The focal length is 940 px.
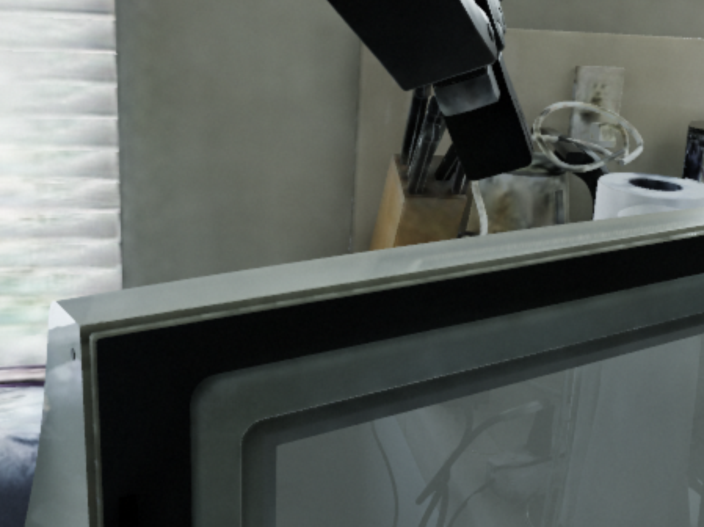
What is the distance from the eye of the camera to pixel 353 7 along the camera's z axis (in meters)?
0.215

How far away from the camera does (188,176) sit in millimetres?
1303

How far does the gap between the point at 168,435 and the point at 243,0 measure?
1.019m

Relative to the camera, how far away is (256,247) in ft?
4.418

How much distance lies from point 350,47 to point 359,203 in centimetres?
21.8

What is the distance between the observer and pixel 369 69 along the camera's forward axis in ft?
4.228

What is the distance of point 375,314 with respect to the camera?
34.8 cm

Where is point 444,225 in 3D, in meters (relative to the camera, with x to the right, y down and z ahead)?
(0.117, -0.049, 1.187)

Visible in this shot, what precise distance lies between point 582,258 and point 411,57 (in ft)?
0.622

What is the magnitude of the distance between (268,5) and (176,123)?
20.2 cm

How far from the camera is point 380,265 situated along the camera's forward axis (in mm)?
363

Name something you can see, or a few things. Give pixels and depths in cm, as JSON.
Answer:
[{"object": "kitchen knife", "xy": [425, 156], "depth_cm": 109.9}]

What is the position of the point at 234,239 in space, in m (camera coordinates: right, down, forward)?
(-0.166, -0.035, 1.338)

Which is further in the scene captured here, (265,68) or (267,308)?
(265,68)

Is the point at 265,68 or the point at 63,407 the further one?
the point at 265,68

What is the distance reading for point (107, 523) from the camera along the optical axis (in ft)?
1.019

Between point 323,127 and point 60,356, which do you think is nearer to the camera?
point 60,356

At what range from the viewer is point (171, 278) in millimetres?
1341
